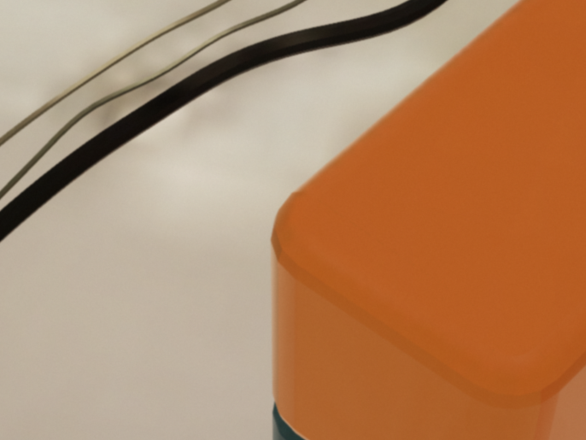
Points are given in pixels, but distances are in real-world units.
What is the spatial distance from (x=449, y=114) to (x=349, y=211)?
0.117ft

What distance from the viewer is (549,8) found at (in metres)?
0.476

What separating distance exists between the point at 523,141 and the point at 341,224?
47 millimetres

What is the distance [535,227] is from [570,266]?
0.041 ft

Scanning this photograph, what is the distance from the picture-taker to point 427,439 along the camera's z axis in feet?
1.487

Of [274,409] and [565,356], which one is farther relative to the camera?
[274,409]

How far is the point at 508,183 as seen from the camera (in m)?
0.447

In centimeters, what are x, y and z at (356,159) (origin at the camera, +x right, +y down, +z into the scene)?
(1.4, -1.4, 45.1)

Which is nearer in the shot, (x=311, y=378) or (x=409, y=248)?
(x=409, y=248)

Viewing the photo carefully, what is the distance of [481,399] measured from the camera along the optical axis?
424mm

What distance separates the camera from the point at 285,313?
18.06 inches

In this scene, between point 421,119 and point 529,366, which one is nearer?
point 529,366

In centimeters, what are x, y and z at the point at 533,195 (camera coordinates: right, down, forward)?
(5.3, -0.5, 44.5)

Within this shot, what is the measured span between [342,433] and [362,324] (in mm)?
54

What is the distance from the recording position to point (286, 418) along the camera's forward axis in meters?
0.499

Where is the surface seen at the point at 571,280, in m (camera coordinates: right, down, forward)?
(0.060, 0.013, 0.432)

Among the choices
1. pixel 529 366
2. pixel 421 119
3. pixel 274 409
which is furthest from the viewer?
pixel 274 409

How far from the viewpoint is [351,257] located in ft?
1.429

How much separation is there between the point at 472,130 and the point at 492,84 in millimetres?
14

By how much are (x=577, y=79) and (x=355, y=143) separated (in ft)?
0.178

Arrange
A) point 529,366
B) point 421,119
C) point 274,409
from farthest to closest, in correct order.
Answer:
point 274,409
point 421,119
point 529,366

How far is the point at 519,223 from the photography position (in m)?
0.441

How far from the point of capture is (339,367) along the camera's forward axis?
0.458m
